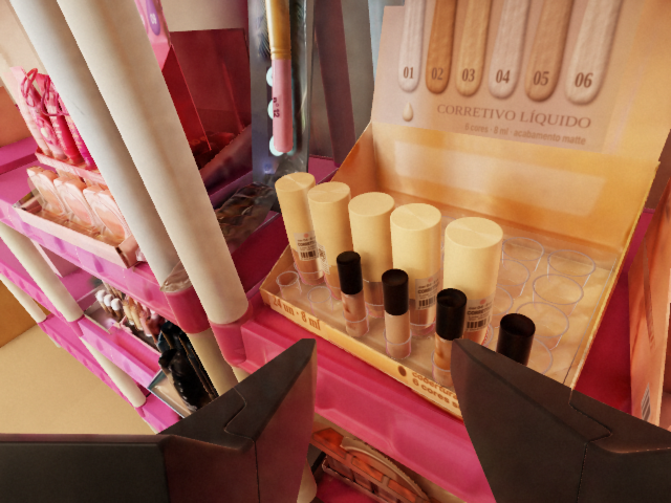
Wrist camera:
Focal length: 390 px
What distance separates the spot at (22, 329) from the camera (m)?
~1.452m
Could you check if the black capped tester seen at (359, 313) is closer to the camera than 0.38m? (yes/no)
yes
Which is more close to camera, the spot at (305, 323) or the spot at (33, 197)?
the spot at (305, 323)
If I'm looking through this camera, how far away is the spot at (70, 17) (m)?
~0.173m
